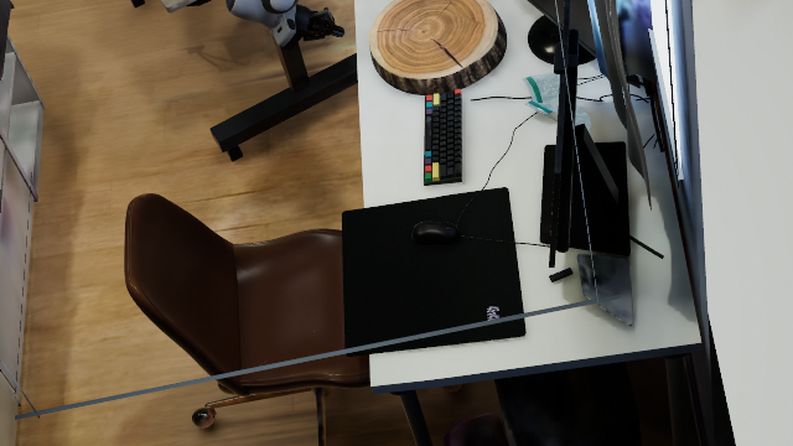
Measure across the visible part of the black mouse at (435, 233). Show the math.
True span: about 11.3 cm
Edges: (412, 233), (459, 233)
Apparent span = 459 - 412 = 47 px
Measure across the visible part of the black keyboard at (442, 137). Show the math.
True span: about 10.1 cm
Edges: (423, 137), (462, 137)
Apparent span = 462 - 423 = 39 px
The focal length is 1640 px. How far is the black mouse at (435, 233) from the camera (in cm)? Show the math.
Distance = focal length * true span / apparent span = 1640 * 11.3 / 47 = 394.3 cm
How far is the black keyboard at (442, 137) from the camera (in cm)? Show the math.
Distance = focal length * true span / apparent span = 1640 * 10.1 / 39 = 424.7 cm
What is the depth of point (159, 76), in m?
5.565
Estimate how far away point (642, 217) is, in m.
3.906
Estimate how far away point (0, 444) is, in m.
4.596
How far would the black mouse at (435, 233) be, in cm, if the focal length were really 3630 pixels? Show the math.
Distance = focal length * true span / apparent span = 3630 * 11.3 / 47 = 872.7 cm
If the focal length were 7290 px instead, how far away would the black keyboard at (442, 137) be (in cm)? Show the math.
Distance = focal length * true span / apparent span = 7290 * 10.1 / 39 = 1887.9 cm
